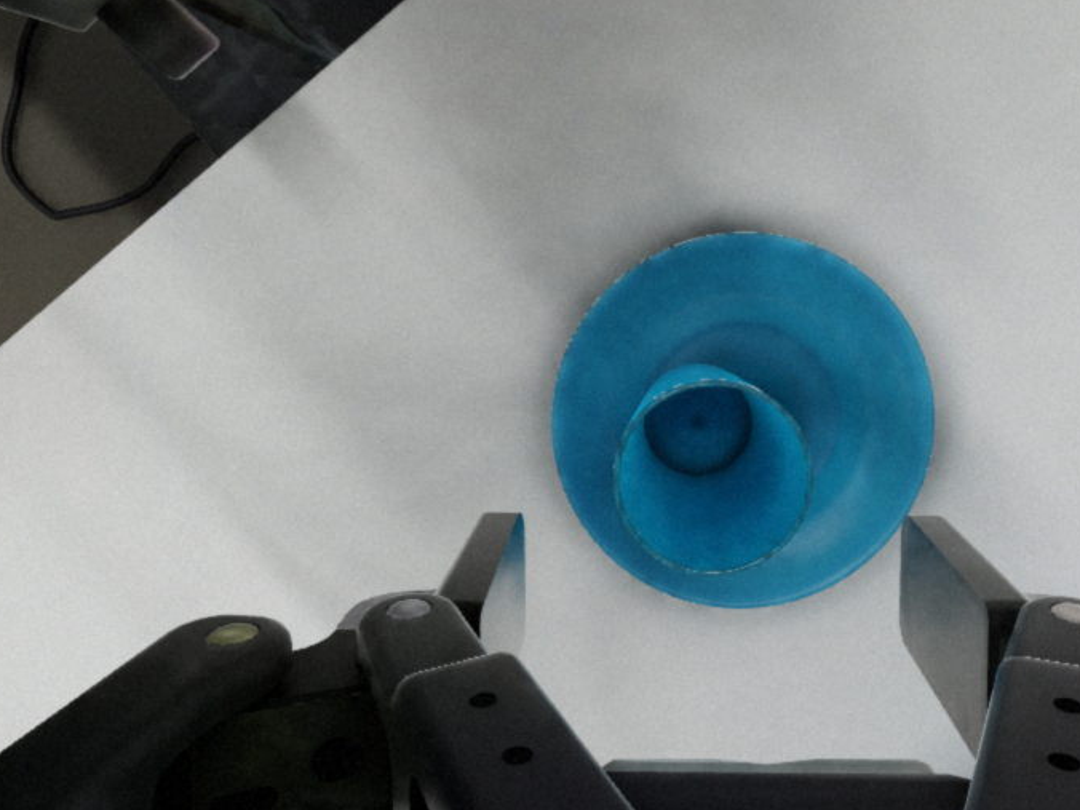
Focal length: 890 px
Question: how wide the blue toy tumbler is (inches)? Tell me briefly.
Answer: The blue toy tumbler: about 1.6 in.

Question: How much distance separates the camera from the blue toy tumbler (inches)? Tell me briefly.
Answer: Its depth is about 9.2 in.

